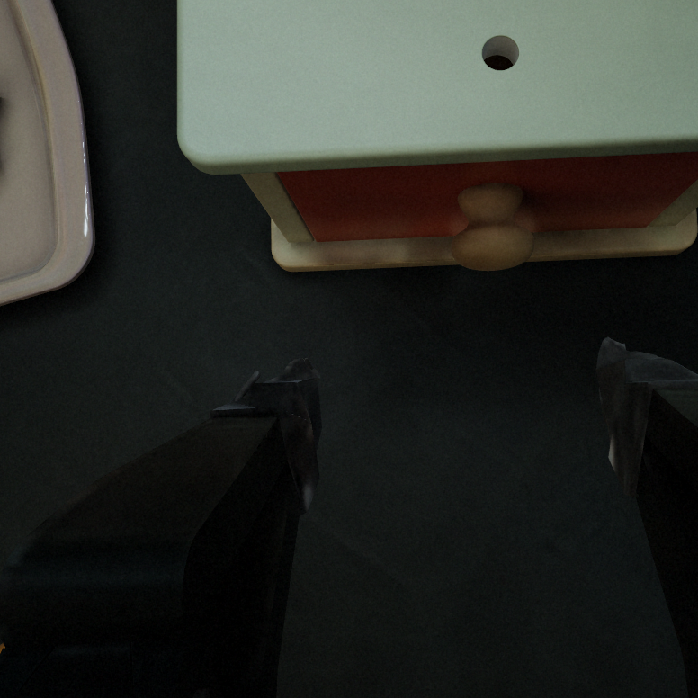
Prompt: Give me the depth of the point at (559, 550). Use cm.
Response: around 25 centimeters

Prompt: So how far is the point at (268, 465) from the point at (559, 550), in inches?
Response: around 7 inches

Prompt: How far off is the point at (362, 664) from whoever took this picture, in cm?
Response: around 25 centimeters

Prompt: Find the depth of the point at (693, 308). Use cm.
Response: around 25 centimeters

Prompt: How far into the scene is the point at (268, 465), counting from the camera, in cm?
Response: around 11 centimeters

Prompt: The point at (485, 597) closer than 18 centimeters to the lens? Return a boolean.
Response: false

